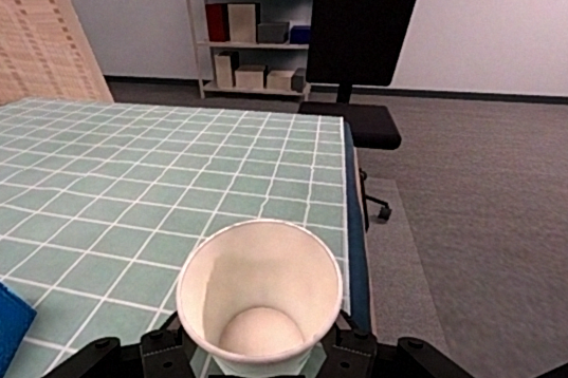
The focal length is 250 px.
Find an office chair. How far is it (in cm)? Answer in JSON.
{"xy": [345, 23], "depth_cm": 114.8}
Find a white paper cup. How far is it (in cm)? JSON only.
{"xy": [256, 316], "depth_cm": 18.0}
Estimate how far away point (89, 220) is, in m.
0.266
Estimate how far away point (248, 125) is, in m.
0.446
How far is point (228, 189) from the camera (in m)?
0.303
